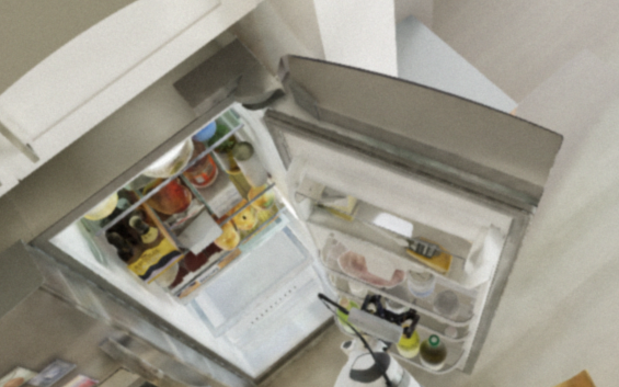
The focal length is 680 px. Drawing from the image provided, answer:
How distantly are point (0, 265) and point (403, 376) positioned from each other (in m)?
0.88

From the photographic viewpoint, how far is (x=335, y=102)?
3.661ft

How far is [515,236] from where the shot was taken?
44.79 inches

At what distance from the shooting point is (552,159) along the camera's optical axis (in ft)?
3.34

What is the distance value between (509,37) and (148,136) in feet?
7.97

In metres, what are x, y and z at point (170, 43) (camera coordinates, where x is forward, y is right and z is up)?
(1.038, -0.213, 0.230)

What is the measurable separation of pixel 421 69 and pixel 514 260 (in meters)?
1.32

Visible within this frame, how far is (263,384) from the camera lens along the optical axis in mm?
2660

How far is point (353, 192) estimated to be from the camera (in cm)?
122.8

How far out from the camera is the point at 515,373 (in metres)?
2.59

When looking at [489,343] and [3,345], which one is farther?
[489,343]

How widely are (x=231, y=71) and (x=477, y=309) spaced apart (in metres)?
0.77

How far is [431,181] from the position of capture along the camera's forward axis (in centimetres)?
110.2

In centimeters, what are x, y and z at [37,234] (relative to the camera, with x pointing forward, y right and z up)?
(115.5, -46.2, -6.9)

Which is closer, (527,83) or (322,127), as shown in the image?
(322,127)

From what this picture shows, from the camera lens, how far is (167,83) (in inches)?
48.72

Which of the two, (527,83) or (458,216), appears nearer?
(458,216)

